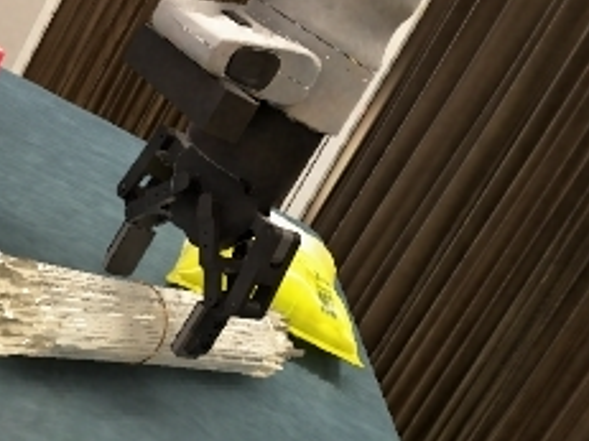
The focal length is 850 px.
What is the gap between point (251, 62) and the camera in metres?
0.461

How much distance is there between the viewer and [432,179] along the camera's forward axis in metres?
1.097

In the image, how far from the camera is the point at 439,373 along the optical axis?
3.466 ft

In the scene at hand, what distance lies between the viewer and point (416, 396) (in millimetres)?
1061

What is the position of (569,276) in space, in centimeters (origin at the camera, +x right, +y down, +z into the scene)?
(32.6, 6.6, 97.6)

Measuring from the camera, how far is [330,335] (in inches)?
28.27

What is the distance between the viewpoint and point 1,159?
792 millimetres

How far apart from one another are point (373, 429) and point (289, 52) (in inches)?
13.08

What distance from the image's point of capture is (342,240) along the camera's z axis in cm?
115.0

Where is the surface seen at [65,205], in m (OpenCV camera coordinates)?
(-0.198, -0.013, 0.770)

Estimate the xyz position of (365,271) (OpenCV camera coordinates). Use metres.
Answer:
(0.096, 0.068, 1.129)

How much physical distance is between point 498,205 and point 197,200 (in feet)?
1.927

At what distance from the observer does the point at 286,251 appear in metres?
0.504

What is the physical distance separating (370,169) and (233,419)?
0.637 m

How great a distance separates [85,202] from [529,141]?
1.748ft

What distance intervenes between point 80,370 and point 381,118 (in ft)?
2.316

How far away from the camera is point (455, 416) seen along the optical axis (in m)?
1.029
